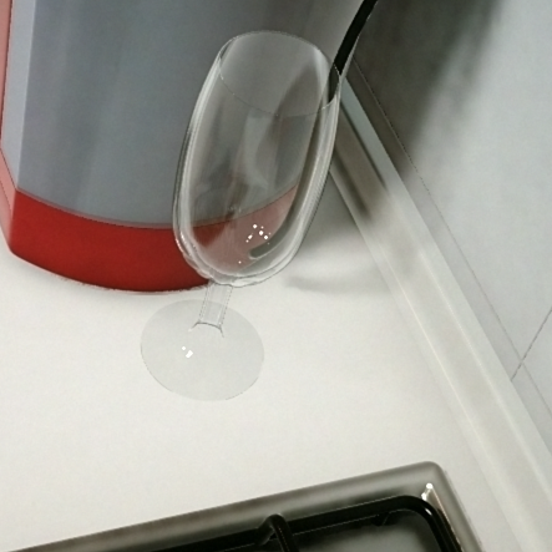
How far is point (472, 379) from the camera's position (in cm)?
77.2

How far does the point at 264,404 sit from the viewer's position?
2.485ft

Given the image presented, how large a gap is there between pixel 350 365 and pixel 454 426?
0.065 m

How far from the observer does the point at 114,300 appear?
78.1 centimetres

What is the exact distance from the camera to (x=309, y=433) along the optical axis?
29.58 inches

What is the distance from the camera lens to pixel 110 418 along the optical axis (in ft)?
2.400

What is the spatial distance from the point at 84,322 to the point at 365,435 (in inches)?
6.41

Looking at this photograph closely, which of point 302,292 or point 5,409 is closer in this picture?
point 5,409

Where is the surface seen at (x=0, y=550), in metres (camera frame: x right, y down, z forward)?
(-0.130, 0.130, 0.671)

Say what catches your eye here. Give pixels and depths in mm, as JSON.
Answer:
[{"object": "clear champagne glass", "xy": [273, 104], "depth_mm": 676}]

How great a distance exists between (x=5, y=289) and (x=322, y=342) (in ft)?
0.577

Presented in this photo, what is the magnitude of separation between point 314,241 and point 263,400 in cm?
12.3

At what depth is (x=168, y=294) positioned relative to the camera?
79.2 centimetres

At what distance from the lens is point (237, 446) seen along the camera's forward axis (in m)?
0.736

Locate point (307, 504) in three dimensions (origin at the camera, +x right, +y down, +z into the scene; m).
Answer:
(0.016, 0.114, 0.714)

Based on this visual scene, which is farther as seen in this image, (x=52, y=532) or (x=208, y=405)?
(x=208, y=405)

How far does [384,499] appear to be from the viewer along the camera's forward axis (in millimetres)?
717

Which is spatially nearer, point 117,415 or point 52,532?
point 52,532
